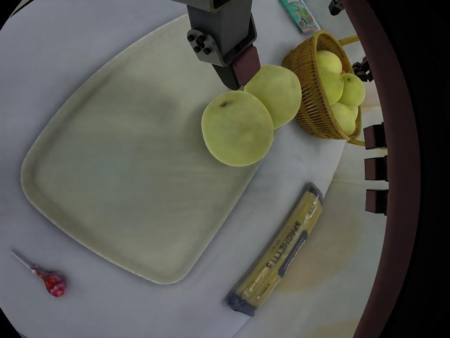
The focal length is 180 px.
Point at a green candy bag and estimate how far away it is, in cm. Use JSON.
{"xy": [304, 18], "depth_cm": 31.6}
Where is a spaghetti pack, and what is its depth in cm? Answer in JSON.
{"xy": [274, 266], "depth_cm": 25.5}
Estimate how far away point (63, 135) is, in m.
0.122
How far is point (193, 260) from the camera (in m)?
0.196
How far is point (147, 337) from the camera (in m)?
0.166
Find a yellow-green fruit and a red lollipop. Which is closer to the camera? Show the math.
Yellow-green fruit: pixel (235, 113), depth ≈ 14.9 cm
Red lollipop: pixel (56, 282), depth ≈ 10.0 cm
Compare the depths: 10.0 < 14.9
Answer: red lollipop
